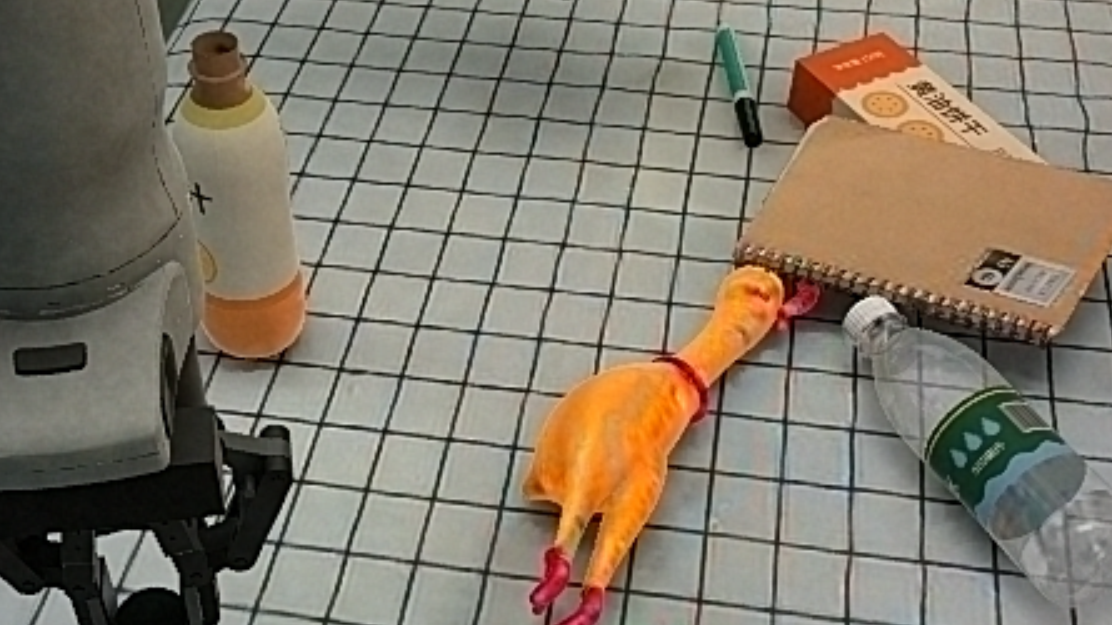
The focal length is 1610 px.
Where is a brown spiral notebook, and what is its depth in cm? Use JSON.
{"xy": [885, 191], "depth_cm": 101.7}
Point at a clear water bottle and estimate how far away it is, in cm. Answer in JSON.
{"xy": [968, 453], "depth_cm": 85.7}
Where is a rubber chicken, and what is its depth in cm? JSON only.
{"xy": [593, 456], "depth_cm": 84.6}
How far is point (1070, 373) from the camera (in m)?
0.971
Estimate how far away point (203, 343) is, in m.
0.997
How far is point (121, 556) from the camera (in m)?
0.876
